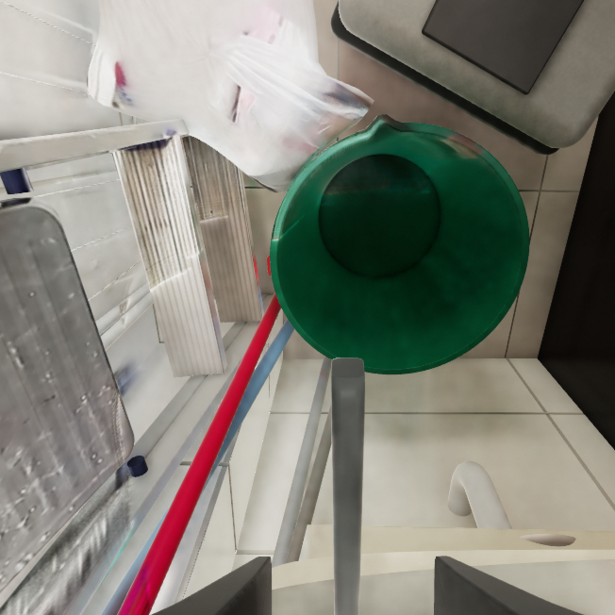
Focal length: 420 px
Q1. How wide is the green bucket at <387, 219>?
(A) 82.0 cm
(B) 39.1 cm
(C) 172.0 cm
(D) 360.7 cm
A1. (B) 39.1 cm

Q2. Judging from the image, how far is the red broom handle at <201, 471> from the green bucket at <387, 219>?
(A) 70.4 cm
(B) 242.1 cm
(C) 130.5 cm
A2. (A) 70.4 cm

